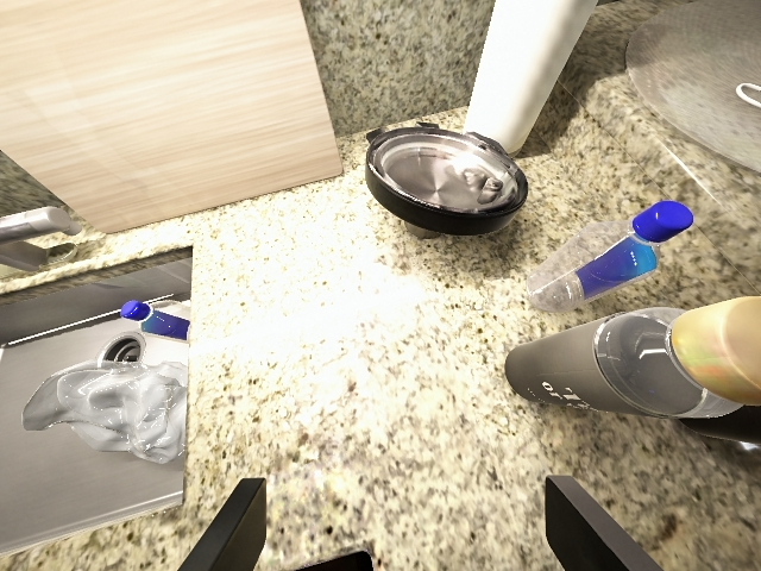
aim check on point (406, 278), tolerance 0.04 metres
no
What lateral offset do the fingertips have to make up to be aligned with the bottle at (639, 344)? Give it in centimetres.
14.9 centimetres to the right
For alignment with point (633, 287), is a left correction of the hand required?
no
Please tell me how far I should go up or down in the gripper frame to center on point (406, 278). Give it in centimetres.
7.6 centimetres up
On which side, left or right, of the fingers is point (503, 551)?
right
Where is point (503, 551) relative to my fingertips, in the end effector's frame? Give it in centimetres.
12.1 centimetres to the right, 21.3 centimetres down and 16.8 centimetres forward
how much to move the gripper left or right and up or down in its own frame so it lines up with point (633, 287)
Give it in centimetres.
35.7 centimetres to the right and 6.4 centimetres up
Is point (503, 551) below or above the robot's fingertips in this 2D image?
below
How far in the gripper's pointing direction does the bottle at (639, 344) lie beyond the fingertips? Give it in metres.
roughly 0.060 metres
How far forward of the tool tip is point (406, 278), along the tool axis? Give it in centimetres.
roughly 29.5 centimetres
